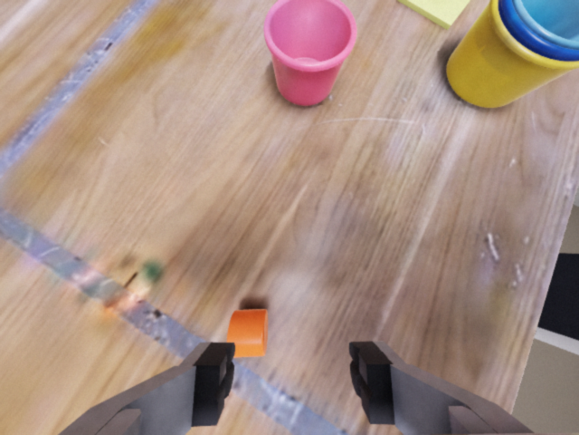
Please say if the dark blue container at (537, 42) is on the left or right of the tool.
right
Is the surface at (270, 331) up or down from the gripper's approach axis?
down
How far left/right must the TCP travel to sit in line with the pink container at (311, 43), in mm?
right 20 mm
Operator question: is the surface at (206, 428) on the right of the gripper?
no
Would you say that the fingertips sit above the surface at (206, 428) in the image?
yes
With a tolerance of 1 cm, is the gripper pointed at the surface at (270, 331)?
no
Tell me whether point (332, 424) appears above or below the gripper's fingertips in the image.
below
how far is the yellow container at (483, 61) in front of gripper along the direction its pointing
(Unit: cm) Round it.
about 3 cm
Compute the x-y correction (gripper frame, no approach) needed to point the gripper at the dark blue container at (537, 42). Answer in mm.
right 166 mm and up 185 mm
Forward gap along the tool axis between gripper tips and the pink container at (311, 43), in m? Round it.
about 0.04 m
